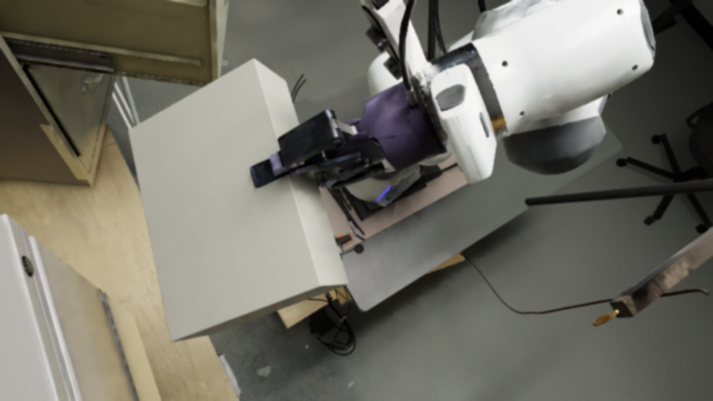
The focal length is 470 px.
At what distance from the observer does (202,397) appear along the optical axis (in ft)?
3.310

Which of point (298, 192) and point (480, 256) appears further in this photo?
point (480, 256)

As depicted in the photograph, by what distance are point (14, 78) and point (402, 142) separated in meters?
0.669

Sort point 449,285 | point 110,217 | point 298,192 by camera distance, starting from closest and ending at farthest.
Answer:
point 298,192 → point 110,217 → point 449,285

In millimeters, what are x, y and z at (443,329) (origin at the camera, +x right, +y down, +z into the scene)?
(393, 587, 2131)

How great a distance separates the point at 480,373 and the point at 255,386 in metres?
0.983

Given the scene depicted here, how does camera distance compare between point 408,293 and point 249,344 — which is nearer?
point 249,344

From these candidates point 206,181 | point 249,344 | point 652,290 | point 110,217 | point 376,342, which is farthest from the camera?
point 376,342

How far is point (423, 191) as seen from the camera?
132.6cm

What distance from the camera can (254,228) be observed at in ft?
1.425

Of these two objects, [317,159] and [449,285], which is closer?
[317,159]

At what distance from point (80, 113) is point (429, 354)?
1.659m

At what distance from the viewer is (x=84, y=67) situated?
730 millimetres

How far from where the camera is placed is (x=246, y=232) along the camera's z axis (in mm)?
437

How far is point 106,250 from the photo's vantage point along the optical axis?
106.9 cm

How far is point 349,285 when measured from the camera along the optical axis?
118.3 cm

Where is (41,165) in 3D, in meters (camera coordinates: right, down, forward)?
(-0.674, -0.074, 1.005)

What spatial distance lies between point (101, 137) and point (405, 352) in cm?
147.4

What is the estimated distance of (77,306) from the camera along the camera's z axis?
1.824 ft

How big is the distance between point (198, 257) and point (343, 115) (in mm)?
968

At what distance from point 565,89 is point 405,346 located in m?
1.843

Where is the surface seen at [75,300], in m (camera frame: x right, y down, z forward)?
(-0.333, 0.118, 0.558)

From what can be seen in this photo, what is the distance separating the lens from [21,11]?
63.4 cm
